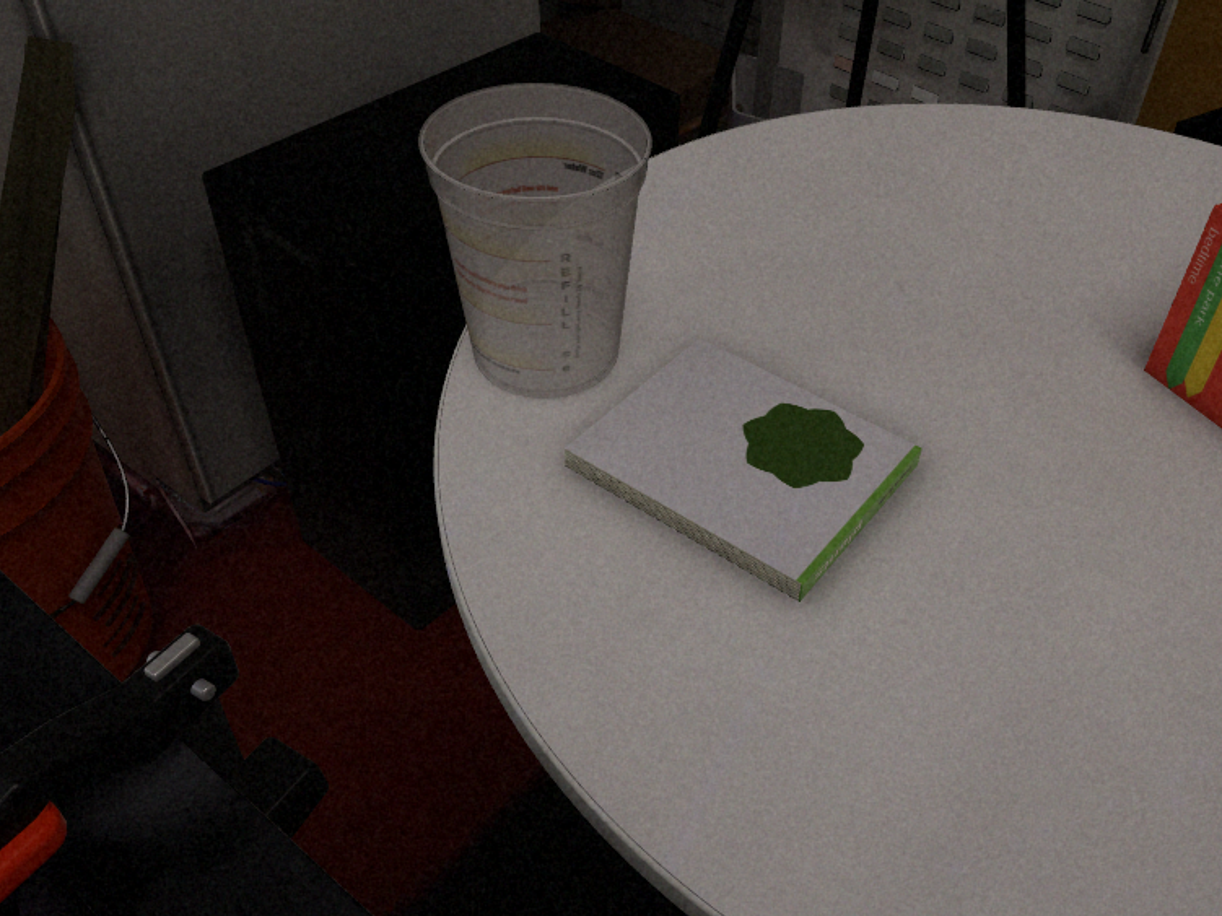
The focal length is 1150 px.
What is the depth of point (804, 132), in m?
0.708
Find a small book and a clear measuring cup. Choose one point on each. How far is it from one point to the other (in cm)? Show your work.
Small book: pixel (755, 464), depth ~ 48.2 cm
Clear measuring cup: pixel (557, 189), depth ~ 52.4 cm
Offset across the image ~ 15.4 cm
Depth offset = 52.4 - 48.2 = 4.2 cm
Total distance = sqrt(offset across the image**2 + depth offset**2) = sqrt(15.4**2 + 4.2**2) = 16.0 cm
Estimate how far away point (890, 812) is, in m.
0.383
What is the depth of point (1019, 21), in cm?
105.4
